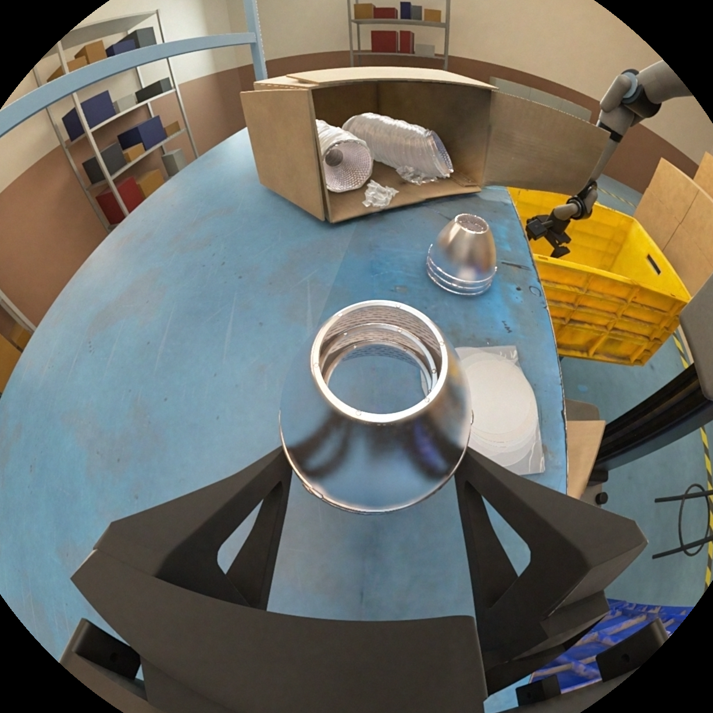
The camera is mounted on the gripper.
Prompt: For the log: distance between the spot at pixel (x=420, y=661) and the spot at pixel (x=574, y=403)?
(A) 1.102 meters
(B) 1.965 meters
Response: A

Prompt: What's the camera depth reading for the stacked reflector at pixel (x=333, y=468)?
(A) 0.071 meters
(B) 0.107 meters
Response: A

Prompt: Would you say the spot at pixel (x=420, y=661) sits under 0.01 meters away from the camera?
(A) No
(B) Yes
Response: A

Prompt: the spot at pixel (x=485, y=573) or the spot at pixel (x=357, y=92) nearer to camera
(A) the spot at pixel (x=485, y=573)
(B) the spot at pixel (x=357, y=92)
Response: A

Prompt: How far is the spot at pixel (x=485, y=573) located from the stacked reflector at pixel (x=333, y=468)?
(A) 0.013 meters
(B) 0.038 meters
(C) 0.022 meters
(D) 0.064 meters
Response: D

Prompt: Distance from camera: which is greater, the spot at pixel (x=574, y=403) or the spot at pixel (x=423, y=397)?
(A) the spot at pixel (x=574, y=403)
(B) the spot at pixel (x=423, y=397)
Response: A

